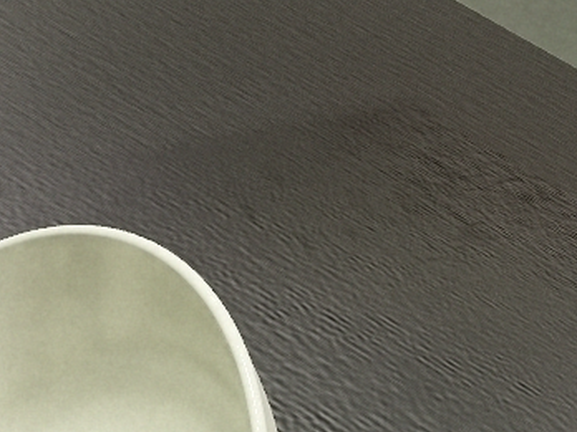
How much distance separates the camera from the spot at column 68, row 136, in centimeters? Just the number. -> 43.1
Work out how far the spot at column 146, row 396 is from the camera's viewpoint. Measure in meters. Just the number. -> 0.252
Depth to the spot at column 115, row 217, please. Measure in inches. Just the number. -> 15.8
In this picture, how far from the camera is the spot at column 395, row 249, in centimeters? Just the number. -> 42.7
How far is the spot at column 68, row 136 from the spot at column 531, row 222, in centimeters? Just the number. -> 20.2
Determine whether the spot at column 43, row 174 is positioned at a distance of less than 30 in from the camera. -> yes
